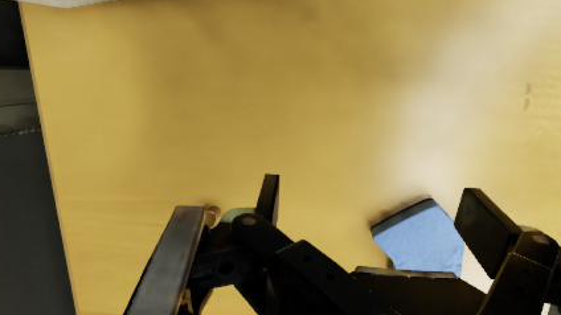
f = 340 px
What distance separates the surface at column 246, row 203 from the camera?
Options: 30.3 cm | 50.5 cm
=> 30.3 cm
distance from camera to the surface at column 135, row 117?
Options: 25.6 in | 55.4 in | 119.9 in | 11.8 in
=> 11.8 in
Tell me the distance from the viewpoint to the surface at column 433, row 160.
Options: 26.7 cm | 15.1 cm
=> 26.7 cm
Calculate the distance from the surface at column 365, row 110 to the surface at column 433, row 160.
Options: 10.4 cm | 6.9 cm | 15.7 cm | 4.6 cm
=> 6.9 cm
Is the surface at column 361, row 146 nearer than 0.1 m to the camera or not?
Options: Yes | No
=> No
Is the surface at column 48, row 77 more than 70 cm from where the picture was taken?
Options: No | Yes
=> No
